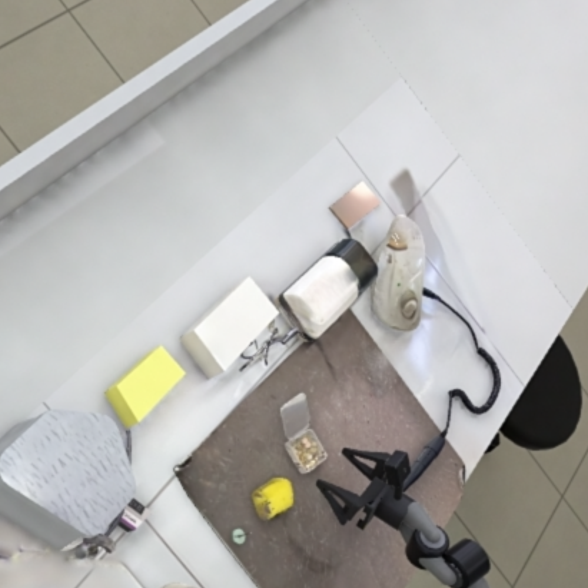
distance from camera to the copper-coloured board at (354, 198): 1.95 m
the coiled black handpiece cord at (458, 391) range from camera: 1.93 m
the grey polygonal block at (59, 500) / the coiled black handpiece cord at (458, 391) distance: 0.91 m
